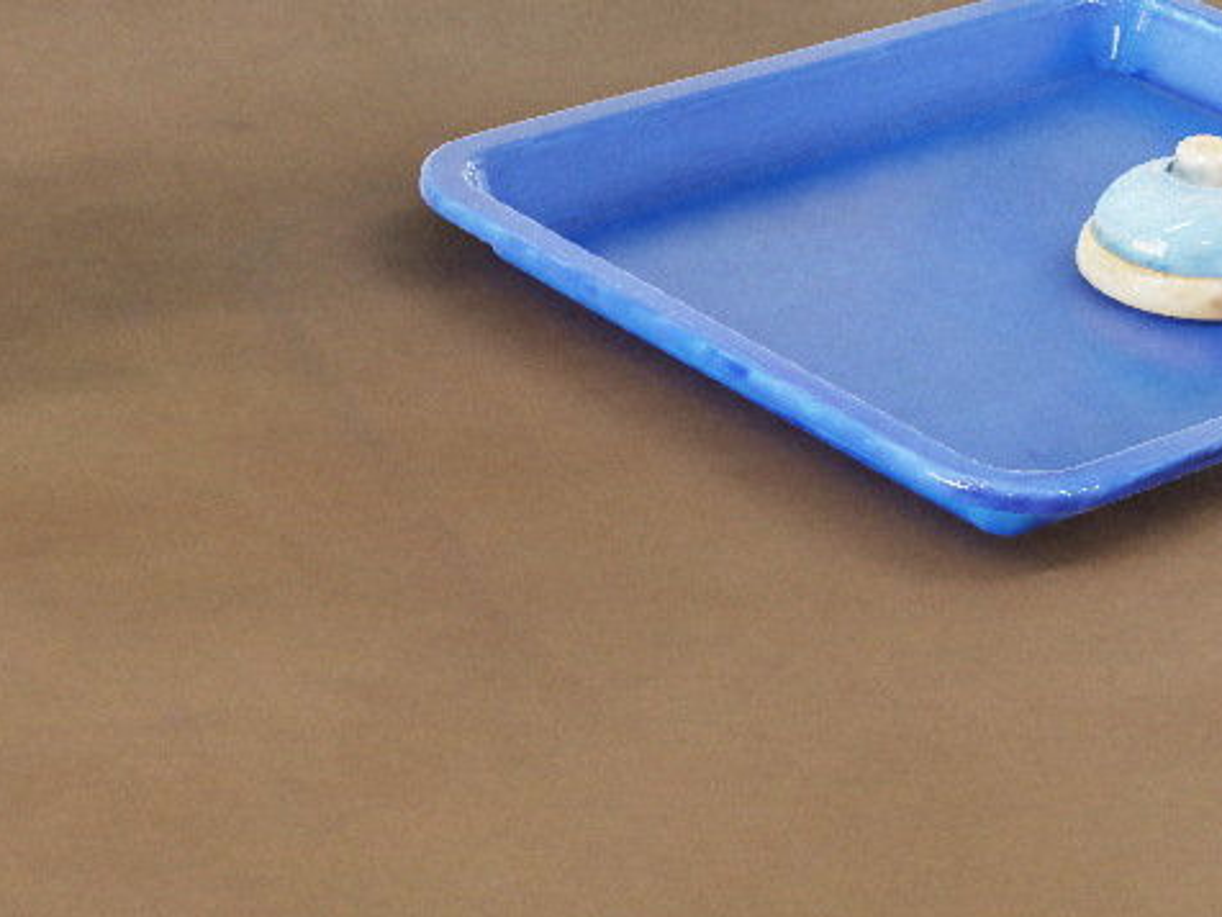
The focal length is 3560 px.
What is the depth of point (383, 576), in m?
0.90
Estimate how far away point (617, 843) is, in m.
0.80
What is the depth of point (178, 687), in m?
0.84
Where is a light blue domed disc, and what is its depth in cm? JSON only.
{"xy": [1138, 253], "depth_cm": 105.8}
